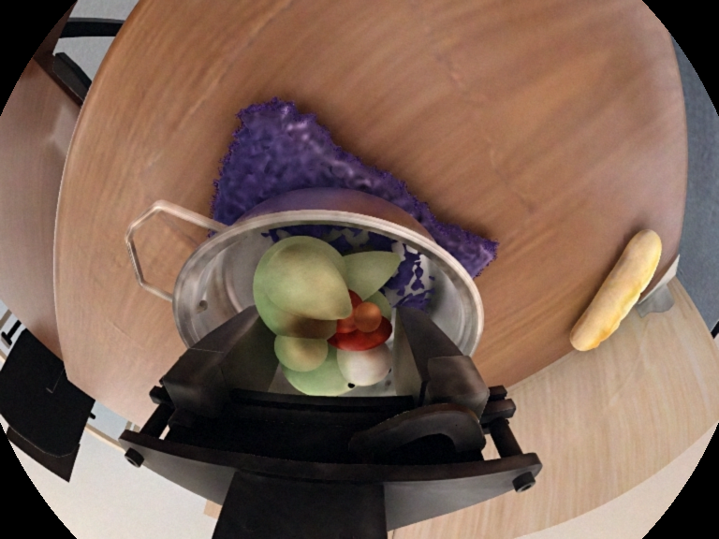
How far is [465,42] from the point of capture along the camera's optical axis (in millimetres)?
60

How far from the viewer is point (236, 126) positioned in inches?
3.01

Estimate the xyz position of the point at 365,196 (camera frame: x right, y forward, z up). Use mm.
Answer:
(2, 75, 21)

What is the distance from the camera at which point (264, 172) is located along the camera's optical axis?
0.07m

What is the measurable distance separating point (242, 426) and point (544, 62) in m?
0.15

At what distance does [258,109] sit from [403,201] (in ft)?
0.18

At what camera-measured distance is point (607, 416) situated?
12.1cm

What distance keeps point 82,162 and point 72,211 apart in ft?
0.12

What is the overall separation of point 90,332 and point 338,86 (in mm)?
274

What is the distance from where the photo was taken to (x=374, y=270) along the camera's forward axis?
80mm

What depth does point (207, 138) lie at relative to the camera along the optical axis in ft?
0.25

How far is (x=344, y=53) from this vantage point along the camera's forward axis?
2.52 inches

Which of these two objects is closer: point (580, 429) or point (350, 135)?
point (350, 135)

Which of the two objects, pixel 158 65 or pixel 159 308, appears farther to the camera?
pixel 159 308

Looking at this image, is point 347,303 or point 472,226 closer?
point 347,303

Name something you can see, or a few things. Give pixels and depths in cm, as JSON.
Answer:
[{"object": "bread", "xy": [632, 271], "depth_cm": 10.0}, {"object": "light green toy", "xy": [289, 279], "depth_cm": 6.0}, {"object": "metal pot", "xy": [225, 272], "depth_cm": 9.8}]

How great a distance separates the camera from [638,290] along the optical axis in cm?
10.1

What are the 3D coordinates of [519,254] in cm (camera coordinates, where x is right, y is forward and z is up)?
(7.6, 11.3, 0.7)
